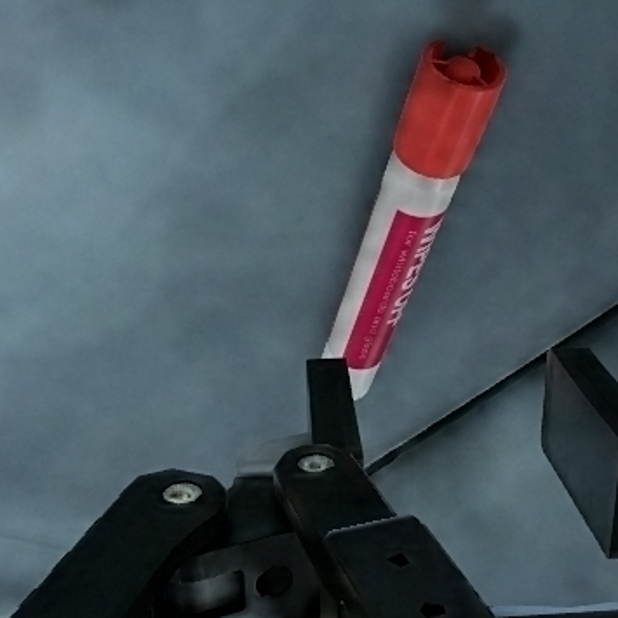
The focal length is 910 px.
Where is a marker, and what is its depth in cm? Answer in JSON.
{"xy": [368, 317], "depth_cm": 24.5}
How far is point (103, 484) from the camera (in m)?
0.326
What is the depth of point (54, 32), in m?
0.191
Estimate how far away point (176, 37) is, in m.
0.193
